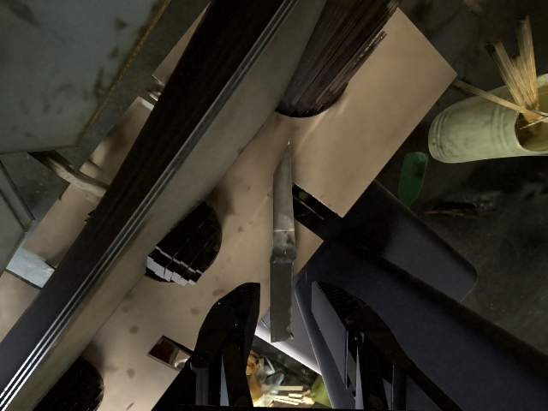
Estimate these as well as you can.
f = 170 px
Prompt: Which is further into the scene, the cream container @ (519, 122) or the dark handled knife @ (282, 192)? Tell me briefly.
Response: The cream container is further away.

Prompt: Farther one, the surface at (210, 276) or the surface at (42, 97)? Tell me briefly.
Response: Looks like the surface at (210, 276).

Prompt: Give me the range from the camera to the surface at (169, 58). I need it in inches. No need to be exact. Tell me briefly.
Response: The depth is 6 inches.

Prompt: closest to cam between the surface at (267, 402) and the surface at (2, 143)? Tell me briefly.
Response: Should be the surface at (2, 143).

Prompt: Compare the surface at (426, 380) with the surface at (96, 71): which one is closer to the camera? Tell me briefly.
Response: The surface at (426, 380) is nearer the lens.

